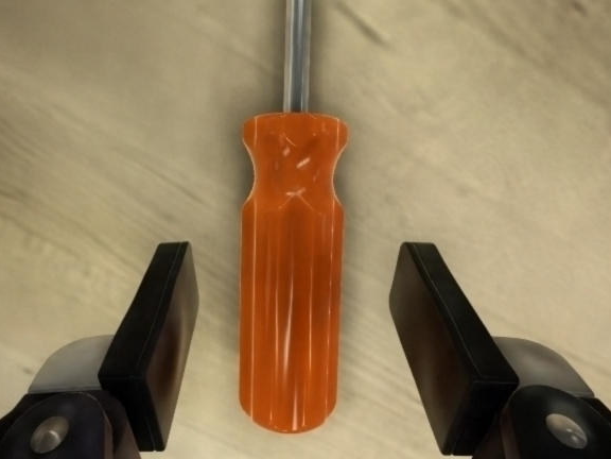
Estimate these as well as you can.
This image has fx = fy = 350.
[request] what's the real distance the spot at <578, 45> to the orange screwdriver located at <277, 262>
Report lengths in centimeters. A rough figure will do.
[reply] 12
[request] what's the real distance the spot at <246, 17> to the spot at <562, 330>
Report lengths in centimeters. A rough figure will do.
[reply] 15
[request] what's the real distance the spot at <317, 22> to the spot at <297, 236>
Report lengths in centimeters. A rough figure will do.
[reply] 7
[request] what's the real distance the spot at <477, 188> to the spot at <342, 353>
Report lengths in centimeters. A rough figure will do.
[reply] 7
[request] Give me the range from the camera to the orange screwdriver located at <277, 262>. Report lengths in centimeters. A rough figure will do.
[reply] 9
[request] Please tell me the depth of the spot at <477, 188> as seen from the camera. Report lengths in centimeters. A rough figure will do.
[reply] 12
[request] Farther one, the spot at <578, 45> or the spot at <297, 236>?
[reply] spot at <578, 45>
